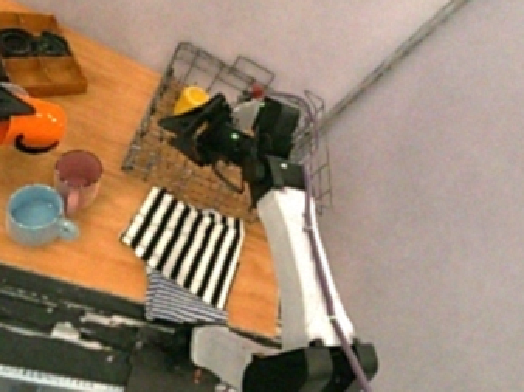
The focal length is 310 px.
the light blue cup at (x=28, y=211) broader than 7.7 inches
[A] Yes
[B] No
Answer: [B] No
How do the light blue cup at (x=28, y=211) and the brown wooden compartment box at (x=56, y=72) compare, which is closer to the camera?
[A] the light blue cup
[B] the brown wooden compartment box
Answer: [A] the light blue cup
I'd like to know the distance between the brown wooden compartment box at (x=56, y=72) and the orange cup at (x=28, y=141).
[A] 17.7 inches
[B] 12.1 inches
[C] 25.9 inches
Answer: [A] 17.7 inches
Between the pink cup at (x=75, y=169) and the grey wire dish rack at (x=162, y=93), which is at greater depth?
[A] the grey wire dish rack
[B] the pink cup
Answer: [A] the grey wire dish rack
